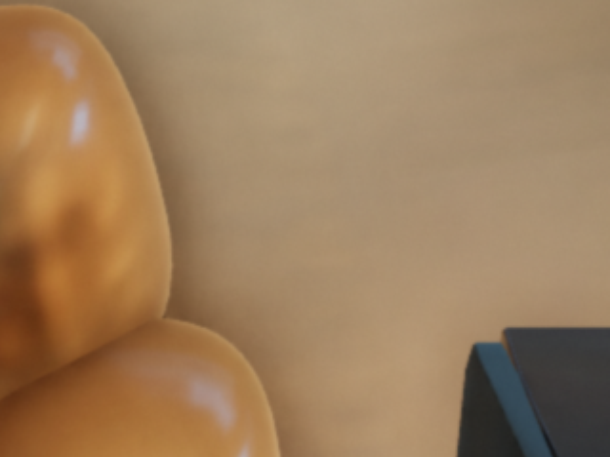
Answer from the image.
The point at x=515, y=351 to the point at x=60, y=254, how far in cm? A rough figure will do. 3 cm.
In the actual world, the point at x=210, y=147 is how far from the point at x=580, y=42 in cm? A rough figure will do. 3 cm.
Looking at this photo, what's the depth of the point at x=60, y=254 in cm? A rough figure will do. 9 cm.
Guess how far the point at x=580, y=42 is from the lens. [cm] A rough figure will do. 12 cm.
